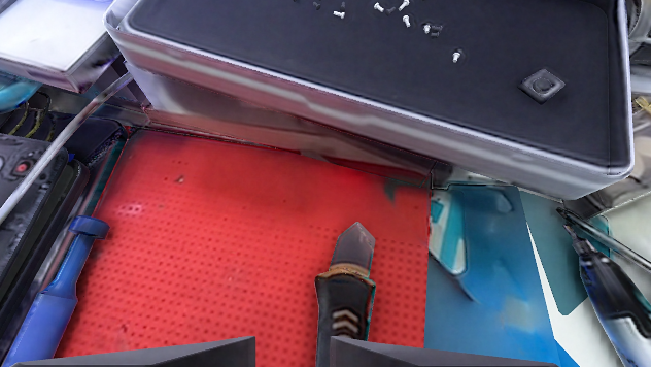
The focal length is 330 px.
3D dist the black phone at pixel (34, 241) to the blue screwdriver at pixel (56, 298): 3.0 cm
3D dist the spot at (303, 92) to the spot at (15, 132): 18.2 cm
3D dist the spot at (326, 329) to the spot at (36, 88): 17.6 cm
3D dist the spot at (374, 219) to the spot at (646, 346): 10.8 cm
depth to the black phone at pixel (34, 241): 13.8 cm
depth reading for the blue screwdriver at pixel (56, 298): 13.1 cm
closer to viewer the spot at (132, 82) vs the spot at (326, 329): the spot at (326, 329)
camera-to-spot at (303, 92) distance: 11.7 cm
